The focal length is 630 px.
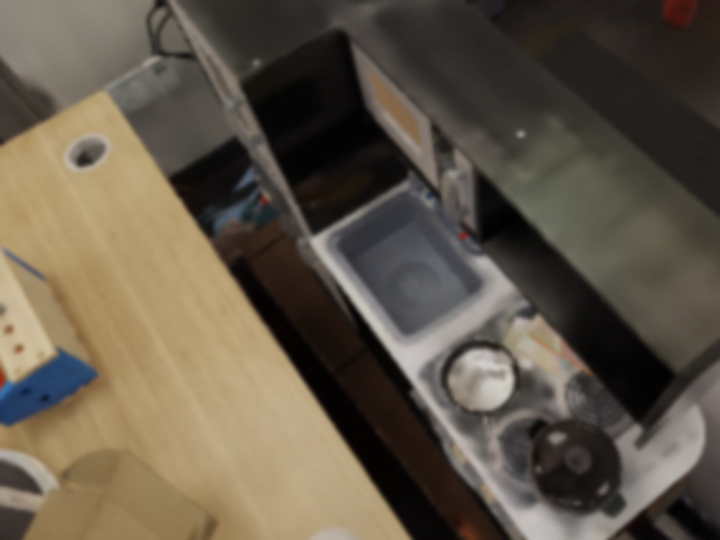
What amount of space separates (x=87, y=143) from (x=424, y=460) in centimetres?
103.5

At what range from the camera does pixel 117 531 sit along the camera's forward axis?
0.843m

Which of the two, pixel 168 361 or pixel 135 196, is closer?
pixel 168 361

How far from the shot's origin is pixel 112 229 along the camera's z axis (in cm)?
123.6

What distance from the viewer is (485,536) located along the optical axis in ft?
4.714

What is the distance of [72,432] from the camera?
1.055 metres

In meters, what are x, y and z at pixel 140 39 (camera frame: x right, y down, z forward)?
(-0.597, -0.641, 1.871)

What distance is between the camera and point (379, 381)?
1673 millimetres

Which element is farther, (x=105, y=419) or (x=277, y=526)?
(x=105, y=419)

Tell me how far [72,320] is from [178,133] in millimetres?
1139

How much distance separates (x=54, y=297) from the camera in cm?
117.5

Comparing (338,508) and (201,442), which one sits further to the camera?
(201,442)

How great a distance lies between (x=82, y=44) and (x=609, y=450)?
66.10 inches

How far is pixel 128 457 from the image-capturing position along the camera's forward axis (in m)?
0.843

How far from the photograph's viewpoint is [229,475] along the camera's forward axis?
96.5 cm

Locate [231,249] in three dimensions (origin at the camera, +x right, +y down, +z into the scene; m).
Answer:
(-0.400, -0.063, 2.111)

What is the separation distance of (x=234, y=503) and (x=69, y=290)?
19.97 inches
